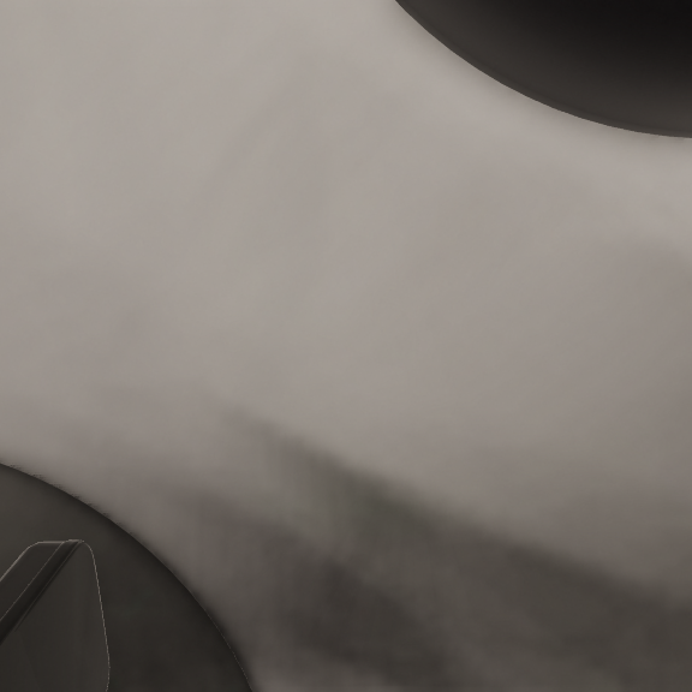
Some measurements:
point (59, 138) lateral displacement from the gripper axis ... left: 7.8 cm
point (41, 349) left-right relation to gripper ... left
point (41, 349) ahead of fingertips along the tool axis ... 6.7 cm
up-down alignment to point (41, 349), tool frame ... up: 0.4 cm
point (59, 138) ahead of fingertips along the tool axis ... 7.6 cm
